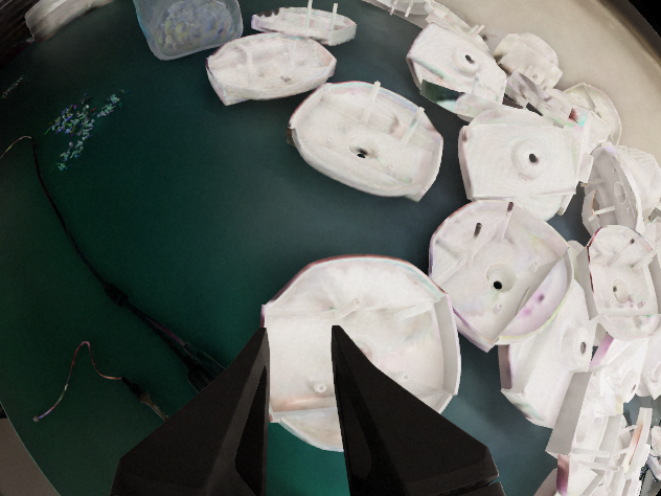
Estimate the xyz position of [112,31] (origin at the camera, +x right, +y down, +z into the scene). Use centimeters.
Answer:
(-34.7, -36.0, 26.9)

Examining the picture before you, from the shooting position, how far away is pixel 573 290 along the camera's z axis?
0.161m

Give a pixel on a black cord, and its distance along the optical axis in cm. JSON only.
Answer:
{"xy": [203, 376], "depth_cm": 13.5}

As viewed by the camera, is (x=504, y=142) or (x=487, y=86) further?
(x=487, y=86)

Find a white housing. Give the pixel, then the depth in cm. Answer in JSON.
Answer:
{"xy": [320, 138], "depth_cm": 20.4}

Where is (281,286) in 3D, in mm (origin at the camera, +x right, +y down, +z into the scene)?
(-31, 24, 176)

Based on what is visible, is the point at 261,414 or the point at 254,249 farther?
the point at 254,249

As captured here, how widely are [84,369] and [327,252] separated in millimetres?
194

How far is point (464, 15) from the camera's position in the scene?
302 millimetres

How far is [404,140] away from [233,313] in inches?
7.00

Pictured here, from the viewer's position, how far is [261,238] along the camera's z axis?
0.185 metres

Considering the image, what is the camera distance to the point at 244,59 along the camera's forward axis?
0.740ft

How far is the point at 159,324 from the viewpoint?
148mm

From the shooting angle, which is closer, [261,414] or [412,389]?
[261,414]

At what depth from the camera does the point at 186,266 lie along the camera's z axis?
170 millimetres

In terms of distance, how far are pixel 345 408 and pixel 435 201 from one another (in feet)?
0.591

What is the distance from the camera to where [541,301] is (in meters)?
0.150

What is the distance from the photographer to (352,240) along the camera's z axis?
195mm

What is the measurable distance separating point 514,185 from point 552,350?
0.128 meters
